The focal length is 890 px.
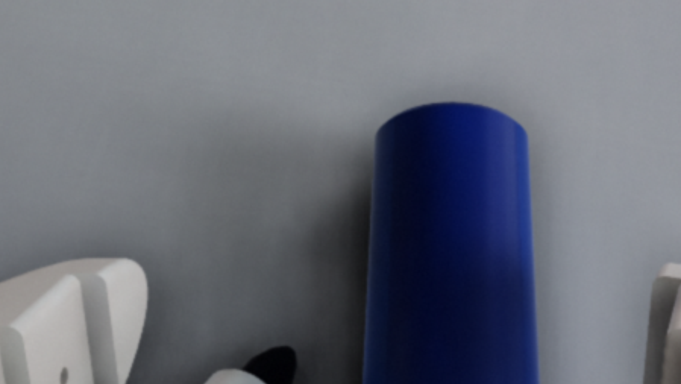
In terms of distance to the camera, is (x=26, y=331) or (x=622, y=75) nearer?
(x=26, y=331)

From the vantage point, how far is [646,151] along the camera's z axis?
0.333ft

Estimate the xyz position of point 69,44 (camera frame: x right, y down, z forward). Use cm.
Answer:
(-3.4, -1.8, 11.4)

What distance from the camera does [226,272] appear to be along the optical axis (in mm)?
100

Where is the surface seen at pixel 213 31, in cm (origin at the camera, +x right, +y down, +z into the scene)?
(-1.6, -2.0, 11.3)

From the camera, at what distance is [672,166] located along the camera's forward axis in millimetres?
100

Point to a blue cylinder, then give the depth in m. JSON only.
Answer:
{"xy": [429, 351], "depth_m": 0.077}

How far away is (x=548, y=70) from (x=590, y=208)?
0.061ft

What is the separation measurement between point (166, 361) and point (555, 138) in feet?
0.16

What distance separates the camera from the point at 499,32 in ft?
0.36

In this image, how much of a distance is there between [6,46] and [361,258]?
2.08 inches

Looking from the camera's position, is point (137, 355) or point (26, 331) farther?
point (137, 355)

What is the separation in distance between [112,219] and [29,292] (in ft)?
0.12

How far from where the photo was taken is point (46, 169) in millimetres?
107

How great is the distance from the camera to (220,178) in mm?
104

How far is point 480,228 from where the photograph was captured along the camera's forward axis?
0.268ft

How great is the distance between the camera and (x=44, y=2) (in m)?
0.12

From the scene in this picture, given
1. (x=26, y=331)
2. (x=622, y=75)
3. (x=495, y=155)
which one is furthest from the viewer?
(x=622, y=75)
